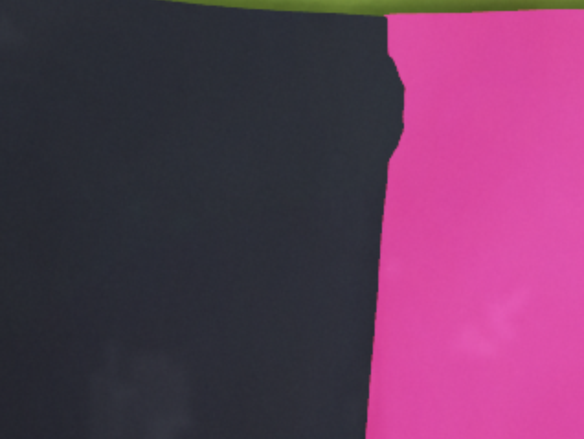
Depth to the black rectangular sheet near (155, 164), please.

The distance from the camera to the black rectangular sheet near (155, 164) is 7.4 inches.

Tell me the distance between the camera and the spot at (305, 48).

The estimated depth of the spot at (305, 48) from the camera is 7.6 inches.

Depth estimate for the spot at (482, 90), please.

The z-distance from the camera to the spot at (482, 90) is 7.5 inches.

